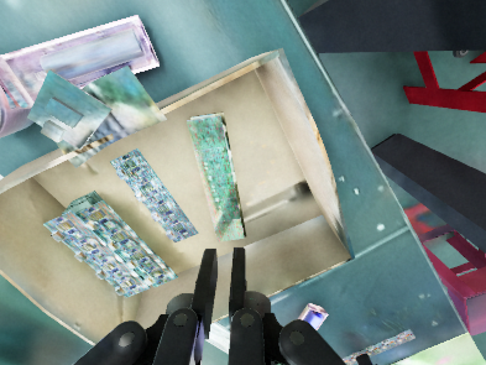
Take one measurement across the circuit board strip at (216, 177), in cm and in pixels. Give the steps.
Physical span ~ 3.4 cm
Endpoints: (201, 180), (234, 174)
Apparent span = sqrt((234 - 201)**2 + (180 - 174)**2) = 34 px
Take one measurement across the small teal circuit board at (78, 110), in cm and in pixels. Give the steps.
Physical span ~ 5.3 cm
Endpoints: (40, 131), (137, 79)
Apparent span = sqrt((137 - 40)**2 + (131 - 79)**2) = 110 px
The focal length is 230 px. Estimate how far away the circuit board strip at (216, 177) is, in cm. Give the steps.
Distance = focal length * physical span / apparent span = 230 * 3.4 / 34 = 23.0 cm
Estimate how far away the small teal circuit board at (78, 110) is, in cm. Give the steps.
Distance = focal length * physical span / apparent span = 230 * 5.3 / 110 = 11.1 cm
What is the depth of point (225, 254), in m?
0.286
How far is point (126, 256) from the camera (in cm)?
23.5
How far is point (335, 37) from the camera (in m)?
0.622
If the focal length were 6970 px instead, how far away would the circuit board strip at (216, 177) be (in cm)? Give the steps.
Distance = focal length * physical span / apparent span = 6970 * 3.4 / 34 = 697.0 cm
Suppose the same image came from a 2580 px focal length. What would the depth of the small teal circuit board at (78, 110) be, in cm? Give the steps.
Distance = focal length * physical span / apparent span = 2580 * 5.3 / 110 = 124.3 cm
